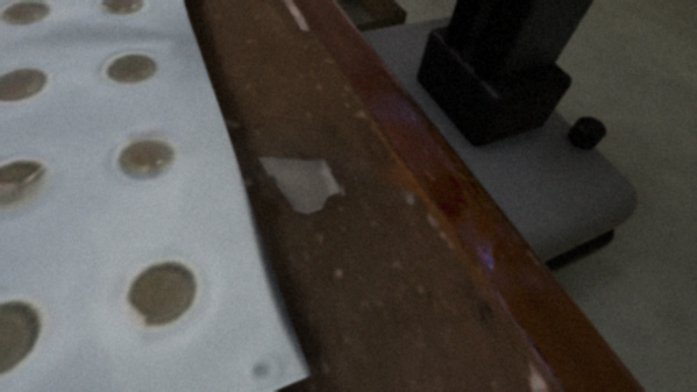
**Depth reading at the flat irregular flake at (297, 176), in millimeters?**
Roughly 142 mm from the viewpoint.

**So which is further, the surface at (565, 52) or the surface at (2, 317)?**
I think the surface at (565, 52).

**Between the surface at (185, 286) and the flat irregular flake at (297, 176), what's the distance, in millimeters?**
57 mm or so.

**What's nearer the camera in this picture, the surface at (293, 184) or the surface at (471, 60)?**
Should be the surface at (293, 184).

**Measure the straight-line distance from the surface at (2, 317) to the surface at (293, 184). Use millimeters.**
Estimated: 83 mm.

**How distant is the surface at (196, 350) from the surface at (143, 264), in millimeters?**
I'd say 26 mm.

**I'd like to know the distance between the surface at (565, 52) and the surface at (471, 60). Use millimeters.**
About 736 mm, straight-line.

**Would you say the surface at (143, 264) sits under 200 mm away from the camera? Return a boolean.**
true

